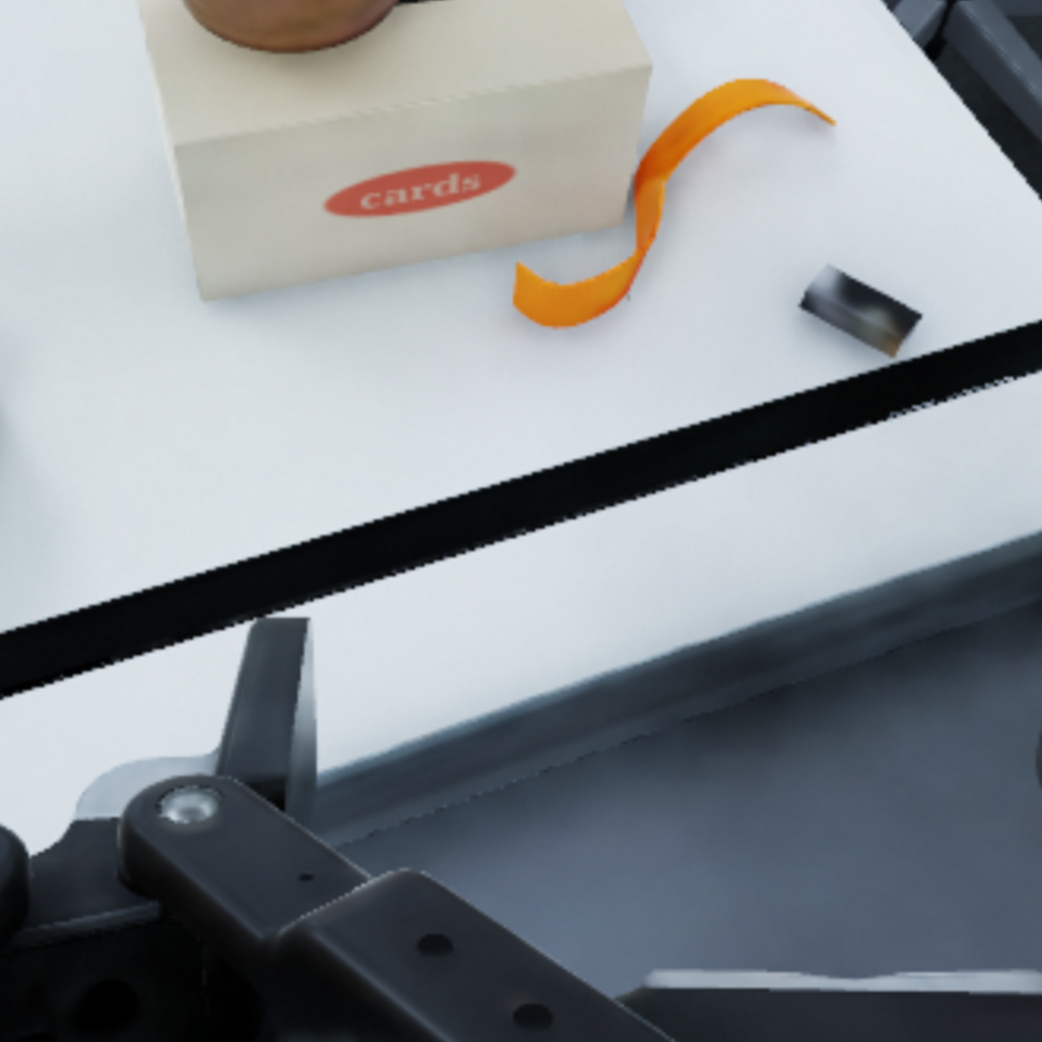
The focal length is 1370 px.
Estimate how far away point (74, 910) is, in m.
0.11
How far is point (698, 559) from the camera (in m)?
0.36
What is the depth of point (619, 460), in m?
0.39
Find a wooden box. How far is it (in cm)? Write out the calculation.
Location: (406, 140)
Endpoints: (162, 128), (639, 39)
Size in the image = sqrt((639 - 162)^2 + (128 - 39)^2) = 485 px
Actual size: about 13.3 cm
Depth = focal length * actual size / size in the image = 1370 * 13.3 / 485 = 37.6 cm
